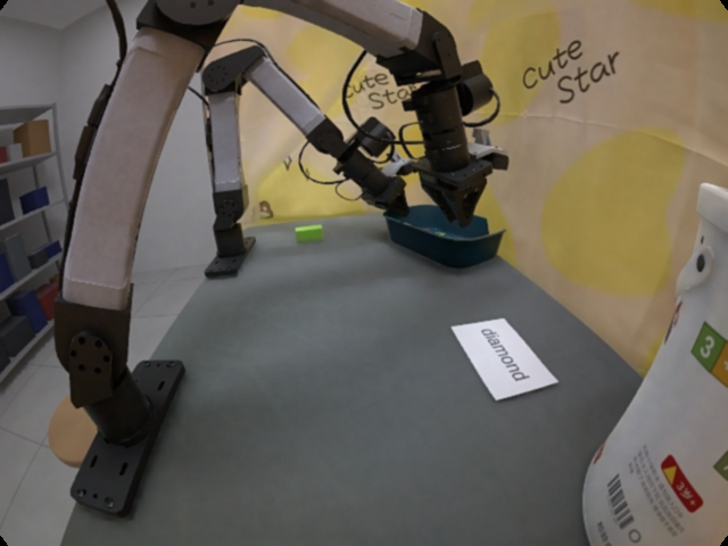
How far is the white word card located at (x=519, y=365) from where the picture was taken, in centimetres?
=> 30 cm
What's the camera depth reading for the green block located at (x=308, y=236), in centimetres?
=> 70 cm
How far into the scene is the blue plastic tray located at (x=449, y=250), counting from the camera, in centimetres?
=> 51 cm
camera to the spot at pixel (x=587, y=418) distance pls
Measure in centimetres.
=> 22 cm
Depth ordering question: the spot at pixel (x=68, y=441) in front of the spot at pixel (x=255, y=458) relative to the camera? Return a boolean.
=> false
Please give distance of the blue plastic tray located at (x=449, y=250) from the white word card located at (x=519, y=365). Measure in centimetres.
=> 25 cm
